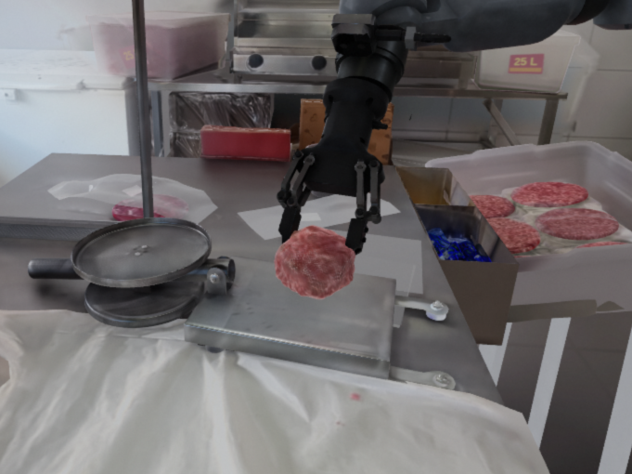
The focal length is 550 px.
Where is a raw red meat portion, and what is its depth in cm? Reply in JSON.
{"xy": [313, 251], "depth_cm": 49.2}
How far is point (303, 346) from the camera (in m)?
0.52
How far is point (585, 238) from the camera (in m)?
1.03
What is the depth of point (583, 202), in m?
1.18
